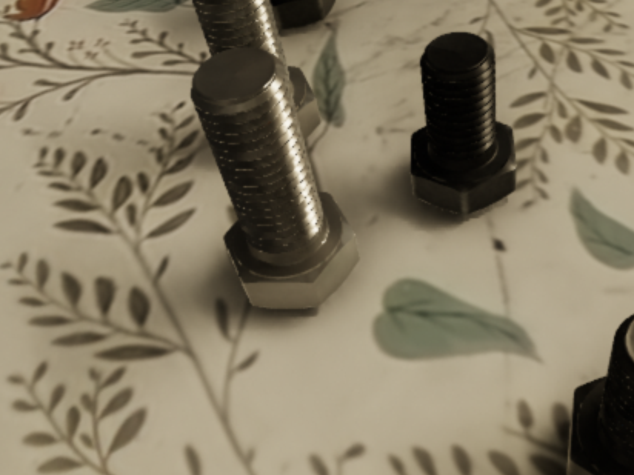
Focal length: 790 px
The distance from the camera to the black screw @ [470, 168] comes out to 16 centimeters.
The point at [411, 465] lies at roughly 13 centimeters from the camera.
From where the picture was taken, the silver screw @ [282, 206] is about 14 centimeters away.
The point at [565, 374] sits 14 centimeters from the camera.
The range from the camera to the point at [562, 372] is 14 centimeters.
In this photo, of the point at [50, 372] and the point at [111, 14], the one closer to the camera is the point at [50, 372].
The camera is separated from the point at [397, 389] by 14 centimeters.
